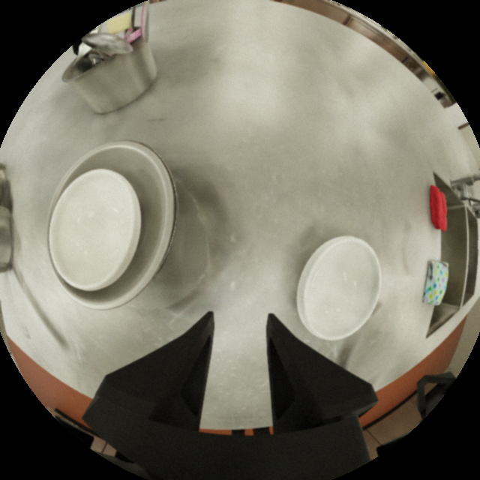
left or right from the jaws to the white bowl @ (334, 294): Right
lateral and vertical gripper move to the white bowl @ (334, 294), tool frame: 0.126 meters right / 0.057 meters down
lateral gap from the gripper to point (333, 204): 0.126 meters right
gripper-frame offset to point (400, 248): 0.295 meters right / 0.011 meters down / 0.144 meters forward
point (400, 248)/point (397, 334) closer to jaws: Point (400, 248)
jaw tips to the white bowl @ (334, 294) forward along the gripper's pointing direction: 0.097 meters
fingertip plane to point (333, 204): 0.147 meters
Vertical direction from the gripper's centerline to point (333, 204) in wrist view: Up
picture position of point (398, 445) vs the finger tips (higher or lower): Lower
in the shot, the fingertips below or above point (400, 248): Below
